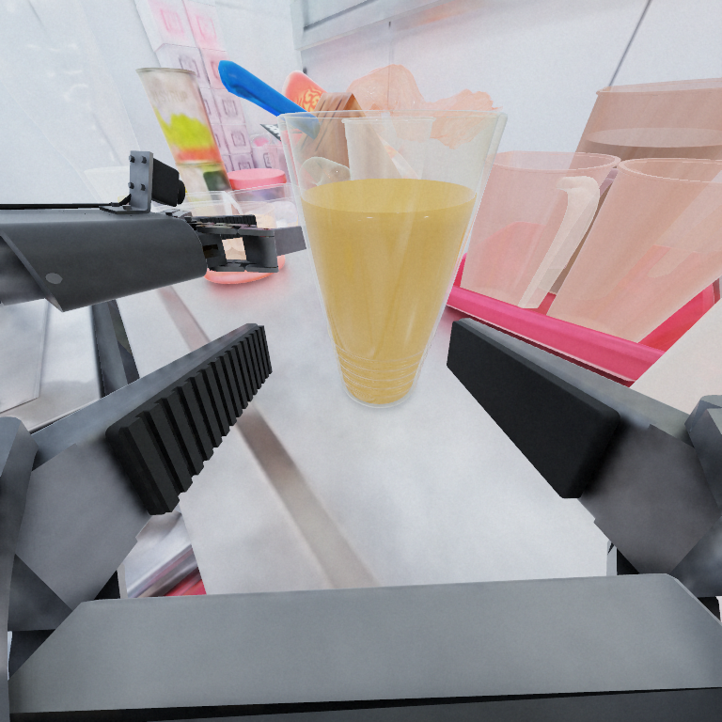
[request] what's the real distance the small carton at (x=202, y=23) to point (x=415, y=533)
A rough figure will do.
[reply] 86 centimeters
[request] Find the distance between point (x=588, y=344) and the camera. A rough figure will do.
[reply] 20 centimeters
[request] For the log: distance between point (x=400, y=673) and point (x=588, y=344)? A rough figure will do.
[reply] 26 centimeters
[request] Which has the larger distance to the camera, the small carton at (x=202, y=23) or point (x=400, y=673)?
[reply] The small carton at (x=202, y=23)
[request] From the camera, how far is point (x=348, y=477)? A rough figure will do.
[reply] 15 centimeters
[request] Compute the depth difference, point (x=212, y=239) minus point (x=350, y=561). A rough figure will do.
[reply] 6 centimeters
[request] Let me know the depth of point (x=415, y=533). A rough figure will do.
[reply] 13 centimeters
